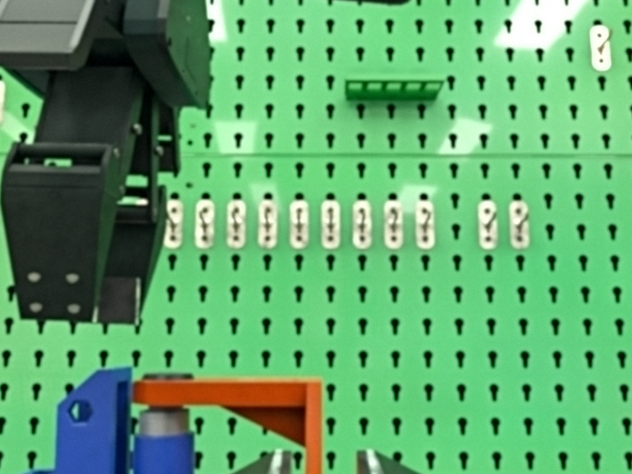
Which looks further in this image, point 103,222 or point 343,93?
point 343,93

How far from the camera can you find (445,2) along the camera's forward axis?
1.059 meters

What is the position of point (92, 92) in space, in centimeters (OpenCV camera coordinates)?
(-8.9, -5.8, 24.9)

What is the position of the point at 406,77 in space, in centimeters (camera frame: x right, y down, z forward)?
(14.1, -24.8, 97.0)

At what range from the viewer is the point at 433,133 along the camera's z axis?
1.020m

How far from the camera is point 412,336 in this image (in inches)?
37.99

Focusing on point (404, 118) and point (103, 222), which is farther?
point (404, 118)

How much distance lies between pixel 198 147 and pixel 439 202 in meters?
0.401

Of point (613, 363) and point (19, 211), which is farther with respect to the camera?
point (613, 363)

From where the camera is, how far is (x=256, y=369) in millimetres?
956

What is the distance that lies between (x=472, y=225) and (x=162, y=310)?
507 mm

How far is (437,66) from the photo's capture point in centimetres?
103.9

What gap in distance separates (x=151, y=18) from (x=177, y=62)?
0.064 ft

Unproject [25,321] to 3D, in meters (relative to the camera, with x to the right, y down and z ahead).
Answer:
(-0.451, 0.132, 0.967)

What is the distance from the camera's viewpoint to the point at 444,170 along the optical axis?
1.009 meters

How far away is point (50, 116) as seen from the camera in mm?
246

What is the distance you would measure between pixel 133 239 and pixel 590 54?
985 millimetres

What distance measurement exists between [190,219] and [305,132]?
234mm

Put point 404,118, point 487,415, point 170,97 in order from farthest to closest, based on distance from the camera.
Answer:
point 404,118, point 487,415, point 170,97

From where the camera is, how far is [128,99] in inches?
9.72

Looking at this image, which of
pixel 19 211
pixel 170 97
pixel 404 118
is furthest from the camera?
pixel 404 118

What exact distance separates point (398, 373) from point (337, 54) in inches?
20.83

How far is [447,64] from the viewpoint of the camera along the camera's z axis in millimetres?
1040
